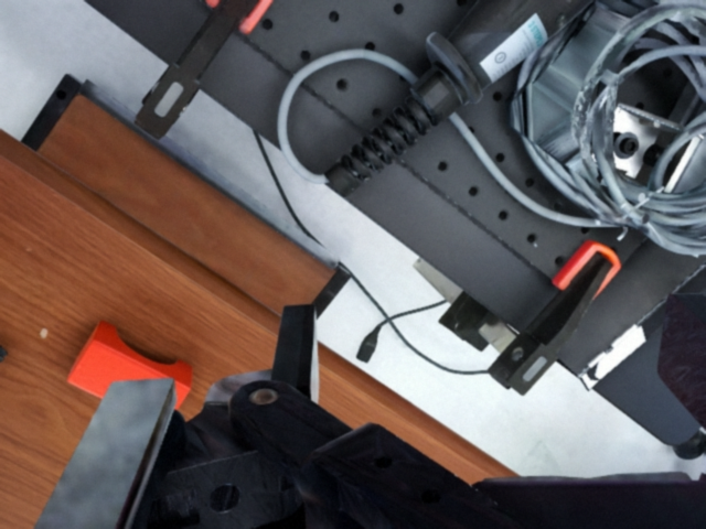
Looking down the gripper's axis, the fingertips are behind the dark grey handheld controller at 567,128 by 22 centimetres.
Looking down the gripper's axis, the fingertips are behind the spot at 627,108 by 25 centimetres.
Looking down the gripper's axis, the fingertips are behind the spot at 29,235 by 21 centimetres.
Looking down the gripper's axis, the fingertips are behind the spot at 475,230 by 26 centimetres.
The arm's lateral step to align the jaws with the dark grey handheld controller is 9 centimetres right.
